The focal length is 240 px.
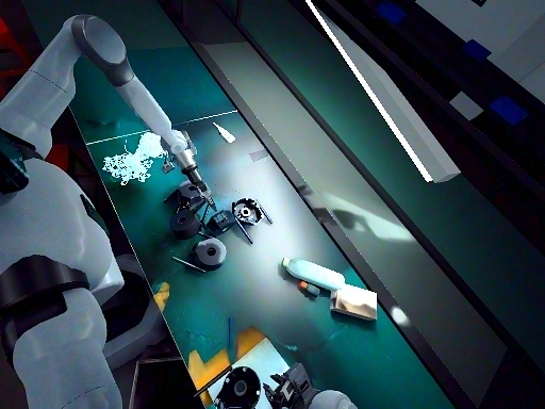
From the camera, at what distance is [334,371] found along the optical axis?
91.4cm

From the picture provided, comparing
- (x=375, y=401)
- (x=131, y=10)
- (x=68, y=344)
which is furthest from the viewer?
(x=131, y=10)

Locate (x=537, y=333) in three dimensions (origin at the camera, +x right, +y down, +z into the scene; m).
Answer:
(1.407, 0.688, 1.260)

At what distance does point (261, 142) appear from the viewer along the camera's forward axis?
4.502 ft

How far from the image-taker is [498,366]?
1.109 m

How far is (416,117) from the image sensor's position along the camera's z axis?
64.5 cm

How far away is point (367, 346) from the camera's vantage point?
992 millimetres

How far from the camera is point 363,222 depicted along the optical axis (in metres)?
1.306

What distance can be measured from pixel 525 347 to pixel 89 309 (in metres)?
1.860

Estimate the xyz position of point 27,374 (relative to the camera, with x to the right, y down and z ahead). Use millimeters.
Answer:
(-340, 235, 328)

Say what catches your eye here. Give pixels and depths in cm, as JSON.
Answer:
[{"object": "small box", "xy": [356, 306], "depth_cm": 99.8}, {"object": "pale blue bottle", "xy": [315, 276], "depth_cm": 99.8}]

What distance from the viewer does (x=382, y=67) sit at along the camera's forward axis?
0.726 meters

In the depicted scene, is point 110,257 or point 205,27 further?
point 205,27

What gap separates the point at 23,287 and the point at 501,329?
180.9 centimetres

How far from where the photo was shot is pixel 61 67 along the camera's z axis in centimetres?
55.8

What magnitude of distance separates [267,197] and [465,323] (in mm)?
1163

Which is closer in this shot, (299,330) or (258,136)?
(299,330)

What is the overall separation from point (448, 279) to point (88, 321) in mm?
1546
